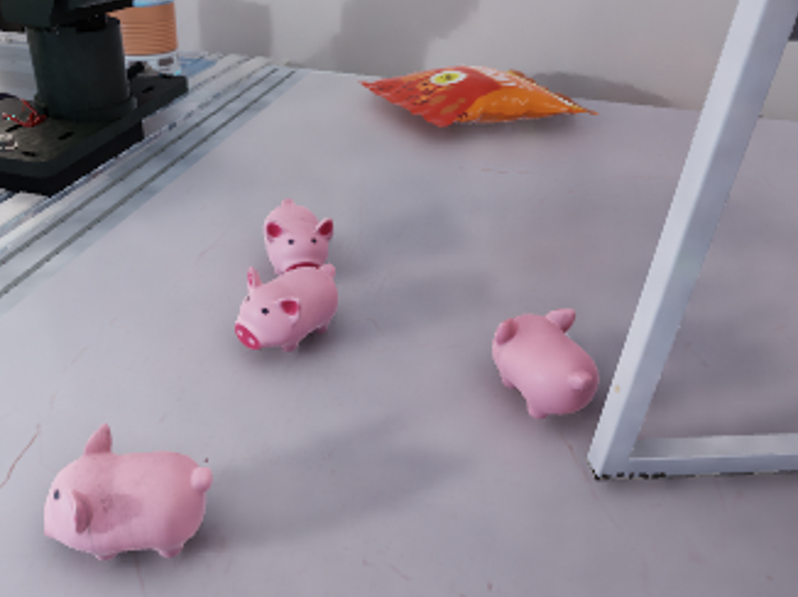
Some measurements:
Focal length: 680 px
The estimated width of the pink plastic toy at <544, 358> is 3.5 centimeters.
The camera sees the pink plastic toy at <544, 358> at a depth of 25.2 centimeters.
